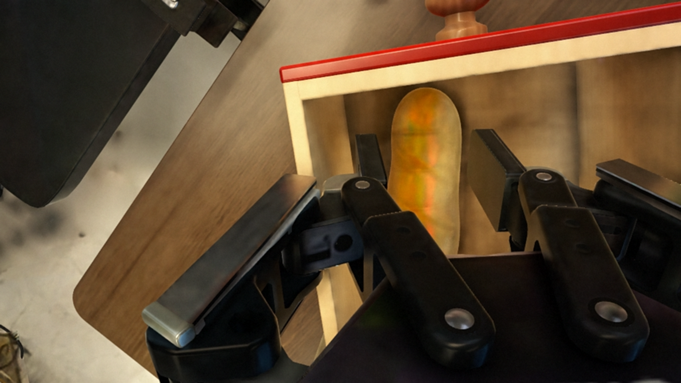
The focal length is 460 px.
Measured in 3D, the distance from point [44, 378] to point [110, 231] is 507 millimetres.
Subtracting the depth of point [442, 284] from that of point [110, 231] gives 1025 millimetres.
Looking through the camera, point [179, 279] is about 89 millimetres away.
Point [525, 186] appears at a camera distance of 123 millimetres.
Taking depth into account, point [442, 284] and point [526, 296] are 19 millimetres apart.
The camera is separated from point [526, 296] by 89 millimetres.
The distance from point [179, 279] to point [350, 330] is 35 millimetres.
